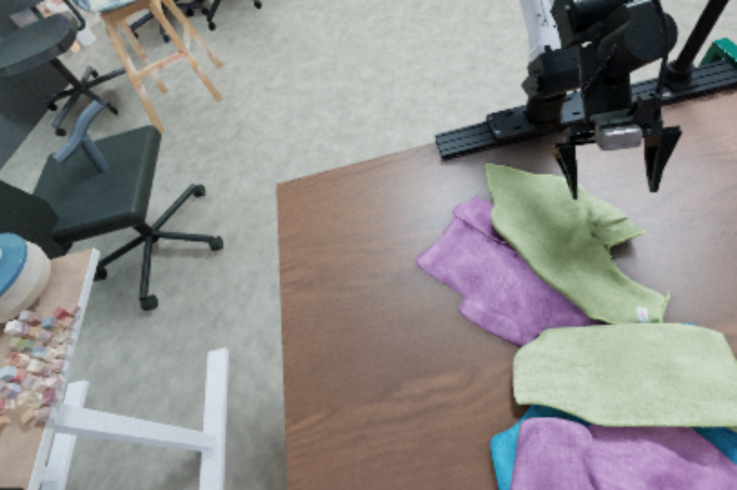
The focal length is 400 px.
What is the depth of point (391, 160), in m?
0.83
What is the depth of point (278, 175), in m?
1.92
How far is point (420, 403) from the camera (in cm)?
57.0
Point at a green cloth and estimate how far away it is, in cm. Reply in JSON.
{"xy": [670, 372], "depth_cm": 48.2}
